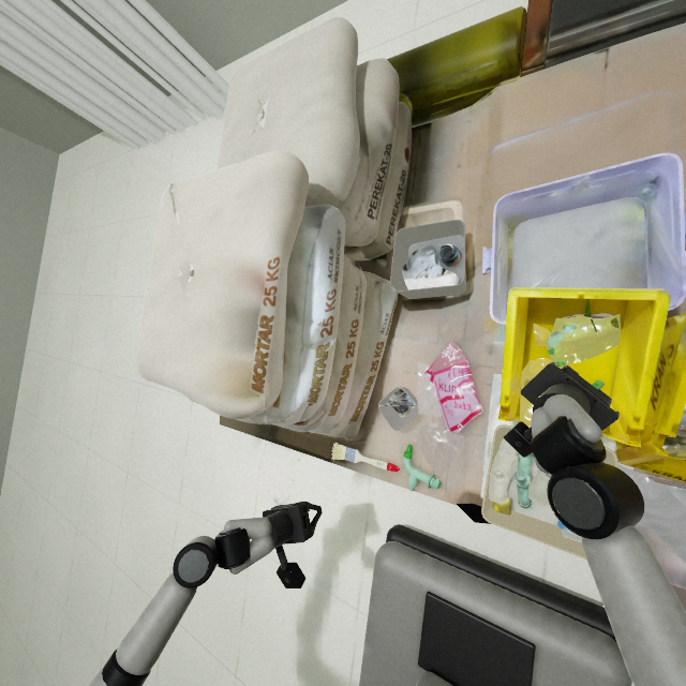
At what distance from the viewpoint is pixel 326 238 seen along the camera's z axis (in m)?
0.628

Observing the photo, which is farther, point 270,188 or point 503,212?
point 503,212

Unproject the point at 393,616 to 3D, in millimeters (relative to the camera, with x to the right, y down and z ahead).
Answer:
(111, 598, 742)

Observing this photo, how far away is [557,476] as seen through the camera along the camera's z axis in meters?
0.347

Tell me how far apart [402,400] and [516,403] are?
30.4 centimetres

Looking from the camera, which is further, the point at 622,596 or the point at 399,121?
the point at 399,121

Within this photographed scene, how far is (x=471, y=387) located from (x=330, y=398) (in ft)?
1.058

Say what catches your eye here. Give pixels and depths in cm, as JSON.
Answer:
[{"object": "bagged green taps", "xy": [568, 340], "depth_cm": 54.3}, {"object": "yellow storage bin", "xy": [640, 356], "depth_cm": 44.7}]

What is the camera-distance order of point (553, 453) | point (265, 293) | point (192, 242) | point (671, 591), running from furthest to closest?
point (192, 242)
point (265, 293)
point (553, 453)
point (671, 591)

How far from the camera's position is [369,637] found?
771mm

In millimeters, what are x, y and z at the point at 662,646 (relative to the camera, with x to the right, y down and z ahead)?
(256, 243, 271)

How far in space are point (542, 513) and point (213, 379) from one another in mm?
615

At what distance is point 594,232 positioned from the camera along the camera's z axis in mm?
612

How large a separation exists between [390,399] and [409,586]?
0.408m

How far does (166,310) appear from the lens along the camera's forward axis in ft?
2.055

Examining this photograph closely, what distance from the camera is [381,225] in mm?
845

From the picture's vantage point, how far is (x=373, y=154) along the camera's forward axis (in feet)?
2.452

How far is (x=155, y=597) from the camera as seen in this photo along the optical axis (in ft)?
1.748
